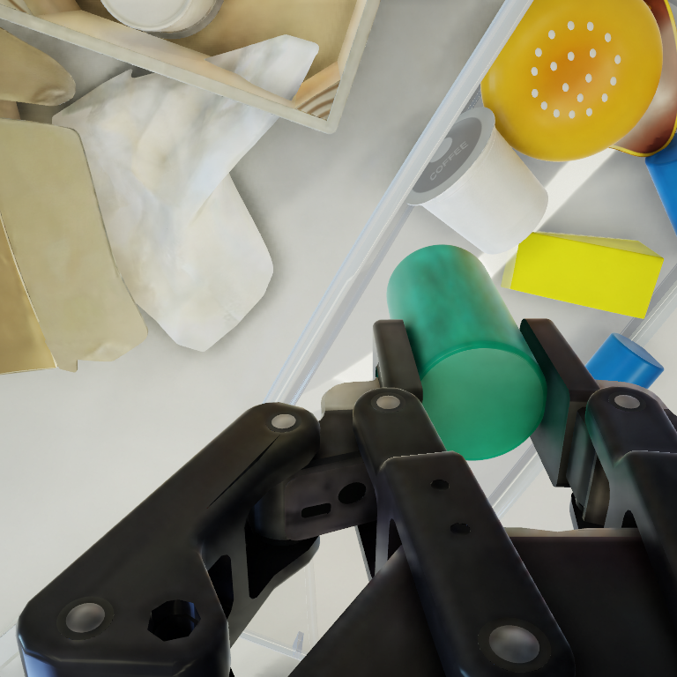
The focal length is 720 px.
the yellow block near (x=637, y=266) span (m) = 0.062
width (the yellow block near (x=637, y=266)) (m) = 0.032
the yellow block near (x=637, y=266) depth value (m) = 0.323
